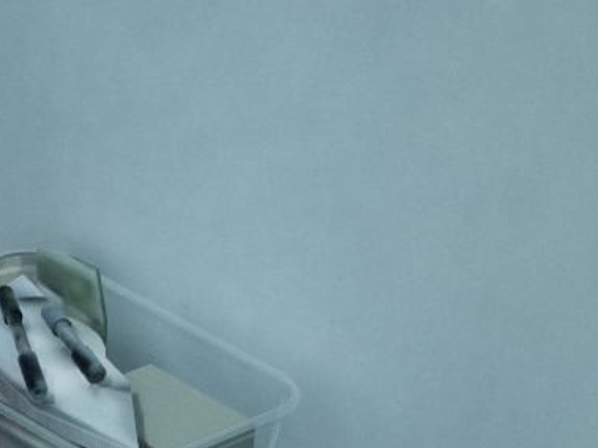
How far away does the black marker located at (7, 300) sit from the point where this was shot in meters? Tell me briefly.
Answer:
Approximately 1.85 meters.
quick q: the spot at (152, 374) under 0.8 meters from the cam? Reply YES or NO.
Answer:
NO
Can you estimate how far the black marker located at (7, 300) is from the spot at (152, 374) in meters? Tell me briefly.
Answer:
Around 0.10 meters.
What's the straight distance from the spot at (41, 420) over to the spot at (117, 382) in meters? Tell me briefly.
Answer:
About 0.06 meters, straight-line.
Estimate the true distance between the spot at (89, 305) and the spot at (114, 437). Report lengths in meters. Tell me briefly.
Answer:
Just about 0.16 meters.
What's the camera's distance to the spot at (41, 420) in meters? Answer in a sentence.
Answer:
It's roughly 1.76 meters from the lens.
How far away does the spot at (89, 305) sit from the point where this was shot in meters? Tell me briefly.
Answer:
1.87 meters, roughly.
